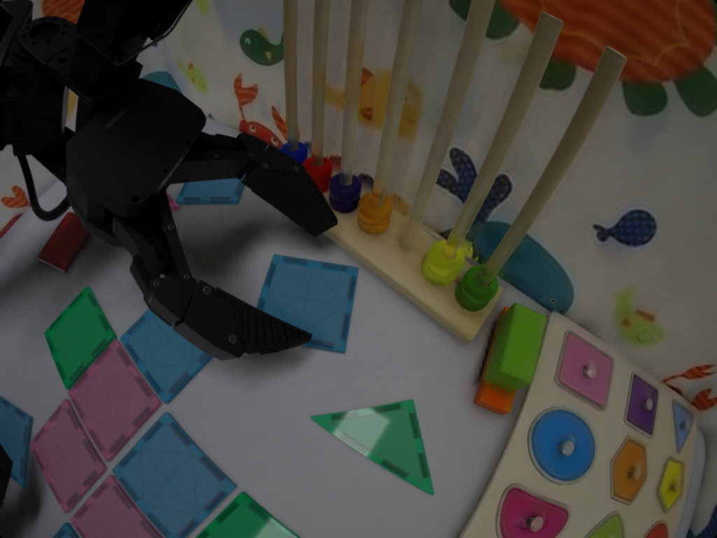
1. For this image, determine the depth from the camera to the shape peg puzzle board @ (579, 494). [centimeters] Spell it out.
Sixteen centimetres
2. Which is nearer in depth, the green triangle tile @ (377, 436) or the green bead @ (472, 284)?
The green triangle tile
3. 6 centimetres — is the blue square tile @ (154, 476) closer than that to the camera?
No
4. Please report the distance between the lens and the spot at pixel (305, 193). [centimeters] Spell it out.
Twenty-two centimetres
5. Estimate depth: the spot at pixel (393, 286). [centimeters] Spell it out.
Twenty-six centimetres
